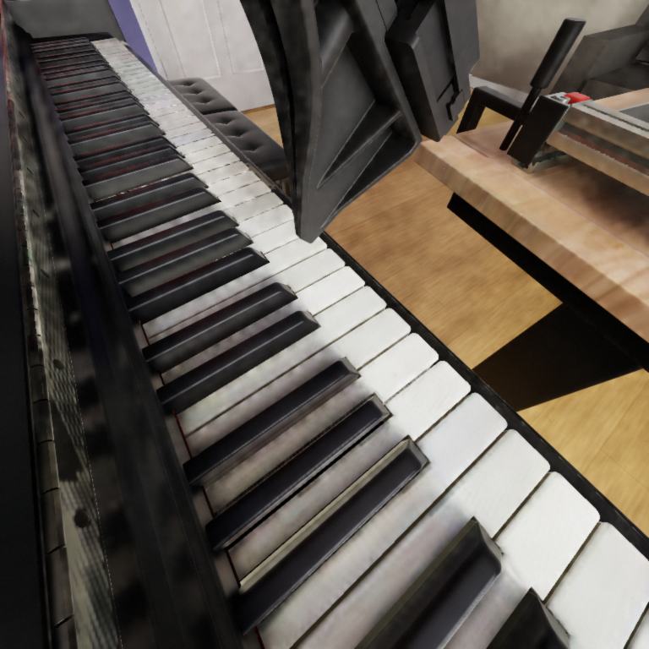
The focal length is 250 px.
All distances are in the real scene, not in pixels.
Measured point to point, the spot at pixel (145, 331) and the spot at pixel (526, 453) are 23 centimetres apart.
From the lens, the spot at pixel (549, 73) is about 31 centimetres away.
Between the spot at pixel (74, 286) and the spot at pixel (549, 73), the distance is 55 centimetres.
